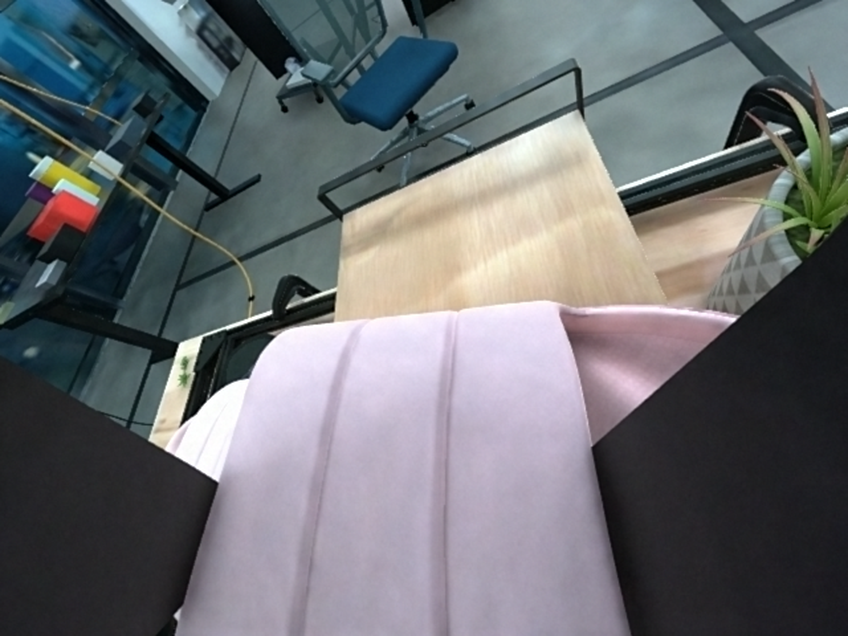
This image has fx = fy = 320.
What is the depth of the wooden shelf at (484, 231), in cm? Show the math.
Real size ≈ 19.5 cm
Opposite edges: (336, 287), (613, 184)
Size in pixels = √((613 - 336)² + (287 - 184)²) = 296 px
Distance = focal length · real size / size in pixels = 320 · 19.5 / 296 = 21.1 cm
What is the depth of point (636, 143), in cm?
128.6
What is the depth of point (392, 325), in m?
0.081
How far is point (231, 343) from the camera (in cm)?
51.4
